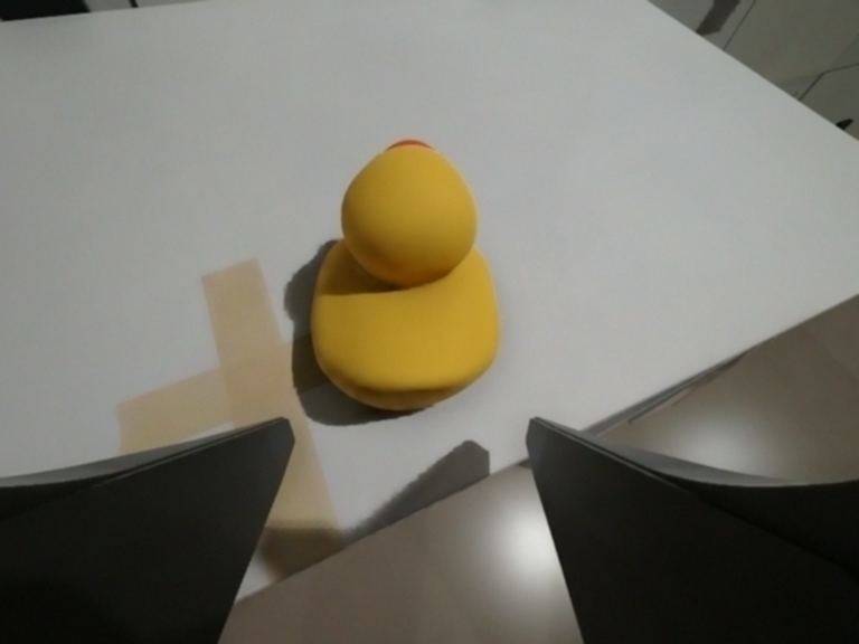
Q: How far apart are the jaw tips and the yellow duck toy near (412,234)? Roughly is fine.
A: 6 cm
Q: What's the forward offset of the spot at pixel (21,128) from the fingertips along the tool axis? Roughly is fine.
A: 16 cm
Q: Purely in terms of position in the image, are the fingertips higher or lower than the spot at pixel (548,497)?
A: higher
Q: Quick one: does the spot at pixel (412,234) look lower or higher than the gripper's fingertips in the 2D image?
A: higher
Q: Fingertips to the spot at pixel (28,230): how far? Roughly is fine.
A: 20 cm
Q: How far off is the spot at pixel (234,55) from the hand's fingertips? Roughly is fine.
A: 29 cm
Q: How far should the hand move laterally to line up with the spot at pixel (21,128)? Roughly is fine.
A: 22 cm left
